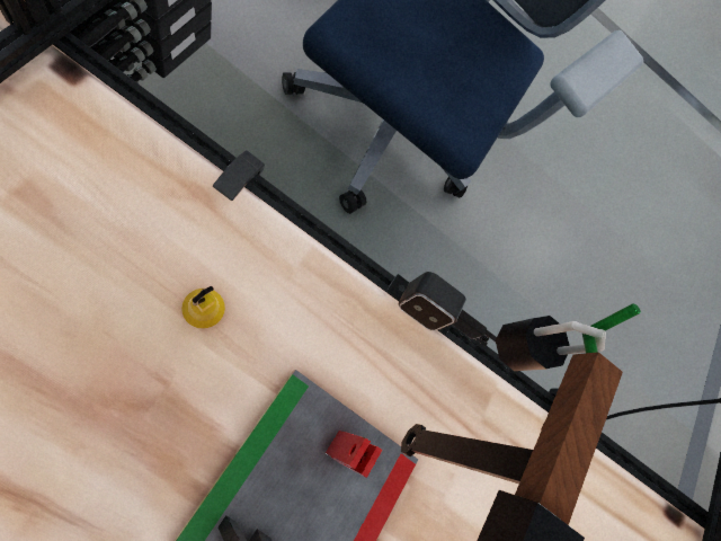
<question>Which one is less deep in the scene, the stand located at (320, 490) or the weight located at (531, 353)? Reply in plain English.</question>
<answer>The closer one is the weight.</answer>
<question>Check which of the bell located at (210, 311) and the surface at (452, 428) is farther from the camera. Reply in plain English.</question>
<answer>Probably the surface at (452, 428).</answer>
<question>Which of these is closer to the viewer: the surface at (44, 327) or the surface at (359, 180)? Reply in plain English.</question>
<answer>Looks like the surface at (44, 327).</answer>
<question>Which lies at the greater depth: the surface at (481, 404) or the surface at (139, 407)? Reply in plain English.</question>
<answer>The surface at (481, 404) sits farther back.</answer>
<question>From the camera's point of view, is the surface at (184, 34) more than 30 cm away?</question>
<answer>yes</answer>
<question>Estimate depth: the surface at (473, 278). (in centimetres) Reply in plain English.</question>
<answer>148.5 cm or so.</answer>
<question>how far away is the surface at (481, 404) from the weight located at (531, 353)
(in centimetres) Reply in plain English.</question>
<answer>Around 25.4 cm, point to point.</answer>
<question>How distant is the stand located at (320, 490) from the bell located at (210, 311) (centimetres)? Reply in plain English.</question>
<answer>Approximately 17.5 cm.</answer>
